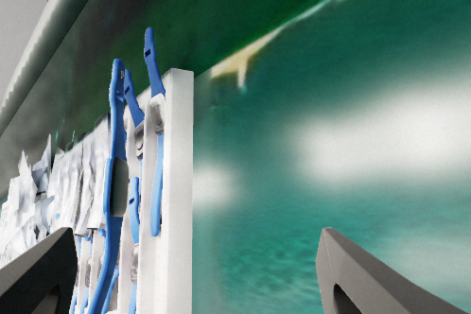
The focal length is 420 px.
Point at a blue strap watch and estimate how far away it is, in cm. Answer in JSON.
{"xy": [156, 113], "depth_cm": 50.0}
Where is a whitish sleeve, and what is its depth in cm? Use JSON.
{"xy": [75, 197], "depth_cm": 69.1}
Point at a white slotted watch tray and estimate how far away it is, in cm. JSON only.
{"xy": [170, 286], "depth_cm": 41.9}
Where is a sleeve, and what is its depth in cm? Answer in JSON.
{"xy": [29, 209], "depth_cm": 97.9}
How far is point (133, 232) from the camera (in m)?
0.515
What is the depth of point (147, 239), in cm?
48.4
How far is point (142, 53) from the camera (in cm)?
66.0
